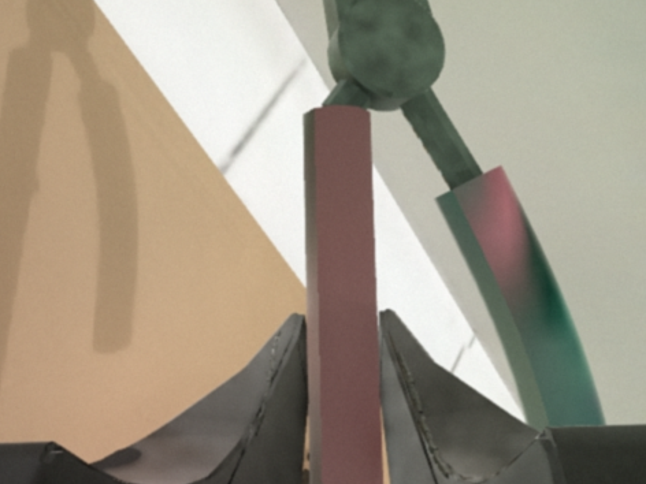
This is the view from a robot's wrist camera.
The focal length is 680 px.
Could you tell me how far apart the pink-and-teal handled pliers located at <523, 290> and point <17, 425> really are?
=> Roughly 0.229 m in a straight line.
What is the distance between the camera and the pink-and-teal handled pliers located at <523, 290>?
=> The depth is 0.151 m.
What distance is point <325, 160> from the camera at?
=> Somewhere near 0.146 m.
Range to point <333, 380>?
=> Close to 0.139 m.
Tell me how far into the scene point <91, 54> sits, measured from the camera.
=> Maybe 0.286 m.
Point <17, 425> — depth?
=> I'd estimate 0.288 m.
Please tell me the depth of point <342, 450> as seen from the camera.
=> 0.136 m, roughly.
